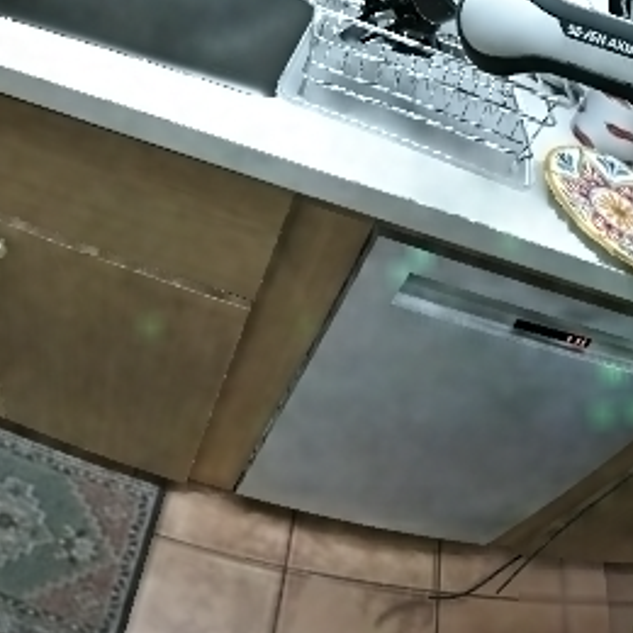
Between the rug at [64, 585] and the dishwasher door at [437, 361], the nearer to the camera turns out to be the dishwasher door.
The estimated depth of point [159, 617] from the camera is 115.4 centimetres.
Relative to the camera, point [412, 600] sits at a depth of 134.1 centimetres.
From the lens, point [427, 546] is about 144.1 centimetres away.
distance from the rug at [64, 585] to point [159, 261] is roughly 77.9 centimetres
